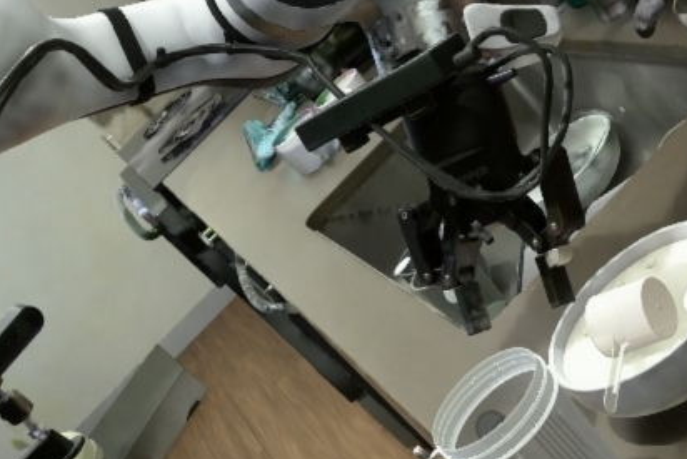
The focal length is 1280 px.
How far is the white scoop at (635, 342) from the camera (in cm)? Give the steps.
Actual size ≈ 5.3 cm
Edges: (598, 351), (673, 334)
Size in pixels = √((673 - 598)² + (351 - 334)²) = 77 px
Depth = focal length · actual size / size in pixels = 1280 · 5.3 / 77 = 88.1 cm
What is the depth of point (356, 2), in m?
0.855
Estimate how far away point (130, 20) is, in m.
0.878
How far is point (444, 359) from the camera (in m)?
1.241
